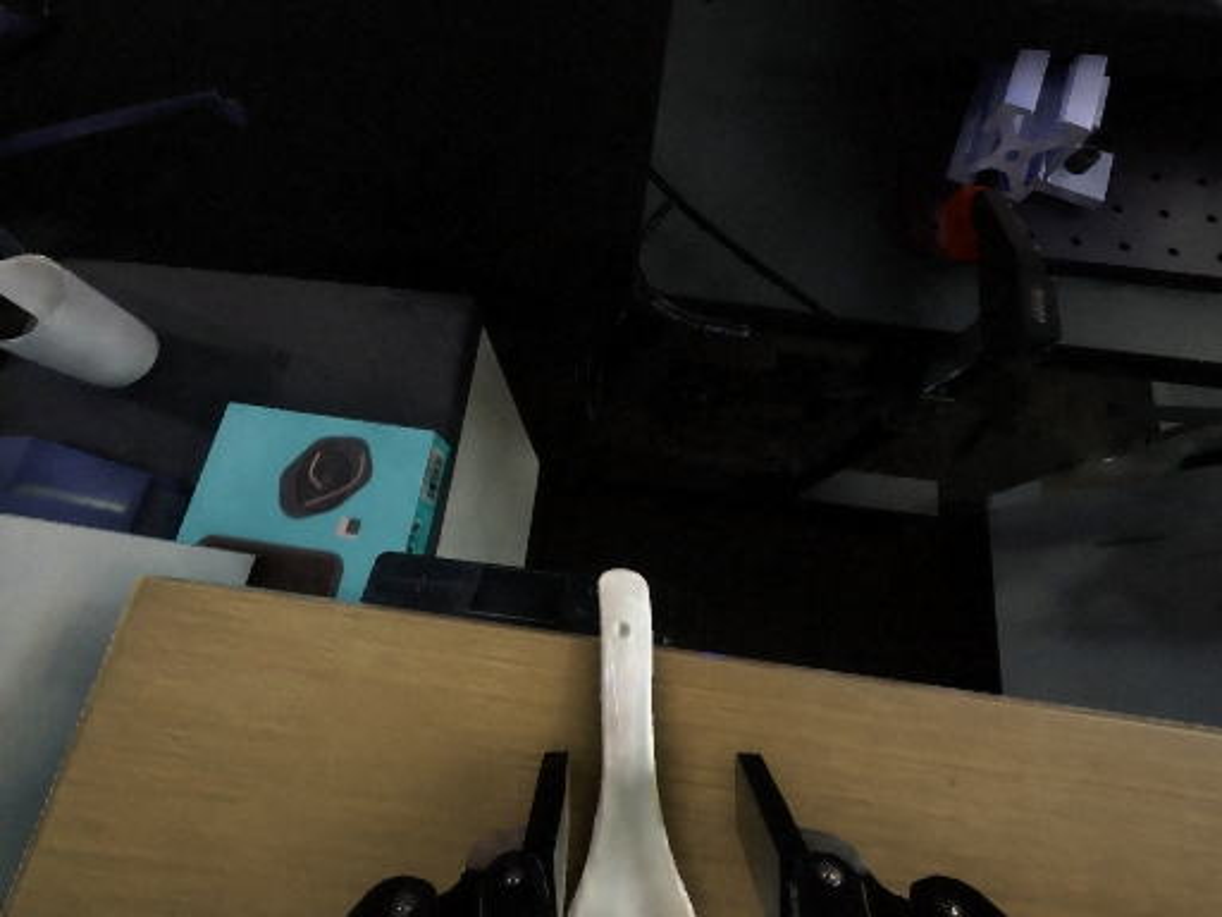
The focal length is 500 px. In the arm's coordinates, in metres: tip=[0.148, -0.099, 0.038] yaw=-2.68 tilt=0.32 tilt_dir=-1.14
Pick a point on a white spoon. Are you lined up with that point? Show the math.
White spoon: at (640, 846)
Where the gripper would land: (648, 771)
Error right in the picture: about -0.003 m
Error up in the picture: about -0.021 m
Picture right, in the arm's axes = (cos(yaw), sin(yaw)) = (cos(-2.68), sin(-2.68)) = (-0.895, -0.445)
Picture up, in the arm's axes = (-sin(yaw), cos(yaw)) = (0.445, -0.895)
Move = error right * picture right + error up * picture up = -0.003 * (-0.895, -0.445) + (-0.021) * (0.445, -0.895) = (-0.007, 0.020) m
New position = tip + move = (0.148, -0.099) + (-0.007, 0.020) = (0.141, -0.079) m
Length of the move = sqrt((-0.007)^2 + 0.020^2) = 0.021 m
Lined up (within 0.02 m)? 0.021 >= 0.02, so no
